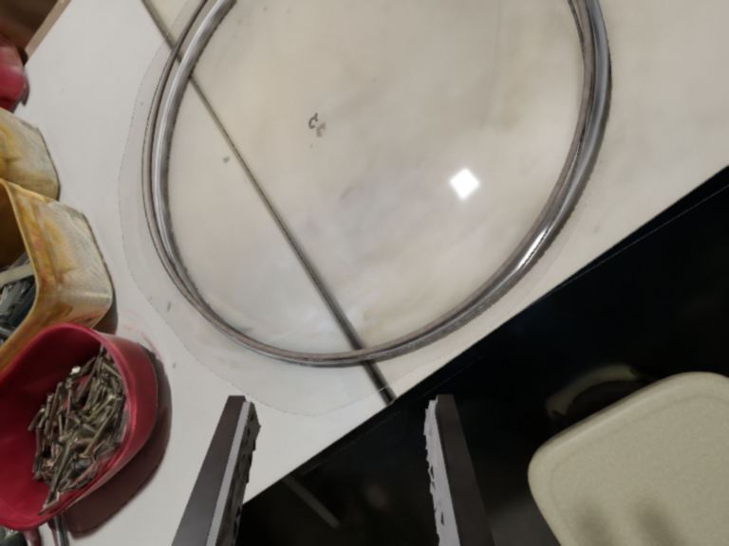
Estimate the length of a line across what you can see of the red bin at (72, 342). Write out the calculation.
Real span ≈ 14.9 cm
Edges: (78, 325), (78, 500)
Span in pixels = 500 - 325 = 175 px
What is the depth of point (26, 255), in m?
0.47
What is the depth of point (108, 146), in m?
0.46
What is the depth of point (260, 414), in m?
0.33
